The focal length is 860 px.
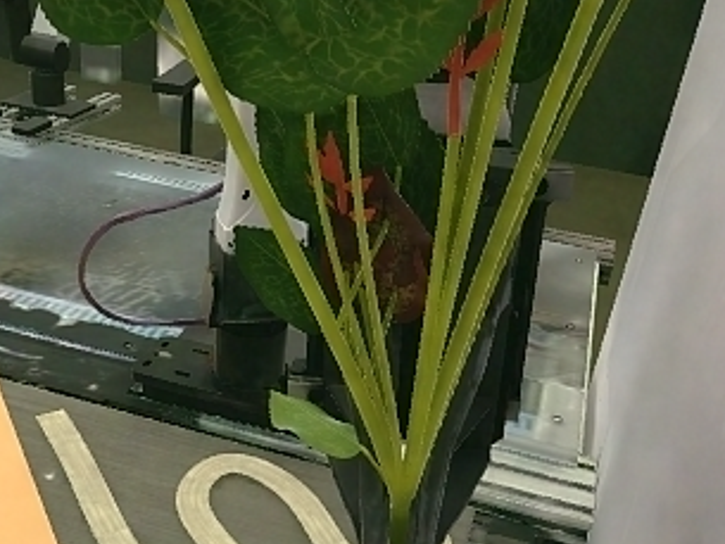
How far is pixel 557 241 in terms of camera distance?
1184 millimetres

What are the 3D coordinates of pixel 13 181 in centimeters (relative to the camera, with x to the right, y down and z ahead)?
(-46.4, -11.7, 115.0)

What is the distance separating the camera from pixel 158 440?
2.302ft

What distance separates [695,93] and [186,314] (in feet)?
1.685

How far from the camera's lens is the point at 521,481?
706mm

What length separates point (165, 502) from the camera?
63.5cm

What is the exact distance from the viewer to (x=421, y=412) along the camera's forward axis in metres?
0.201

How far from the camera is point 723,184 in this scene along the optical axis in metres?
0.498

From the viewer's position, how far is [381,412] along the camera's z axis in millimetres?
202

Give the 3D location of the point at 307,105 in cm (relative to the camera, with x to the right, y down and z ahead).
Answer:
(-0.9, -2.8, 15.1)

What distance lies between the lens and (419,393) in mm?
198

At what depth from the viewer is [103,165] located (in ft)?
4.070

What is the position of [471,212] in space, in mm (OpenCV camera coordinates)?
(21, -11, 168)
